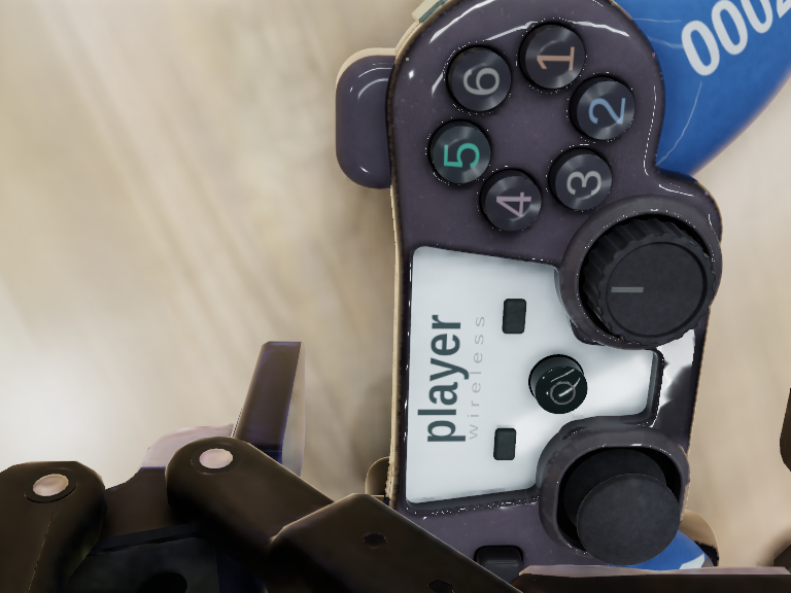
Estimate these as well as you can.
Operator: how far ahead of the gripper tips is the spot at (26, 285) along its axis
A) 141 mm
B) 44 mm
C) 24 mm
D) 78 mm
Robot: C
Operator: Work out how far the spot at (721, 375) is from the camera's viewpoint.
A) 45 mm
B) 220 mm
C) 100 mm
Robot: B
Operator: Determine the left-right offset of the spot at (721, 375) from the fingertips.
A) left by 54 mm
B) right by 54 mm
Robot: B
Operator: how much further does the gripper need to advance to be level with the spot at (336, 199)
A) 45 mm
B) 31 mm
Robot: B
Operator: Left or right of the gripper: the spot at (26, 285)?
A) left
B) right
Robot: A
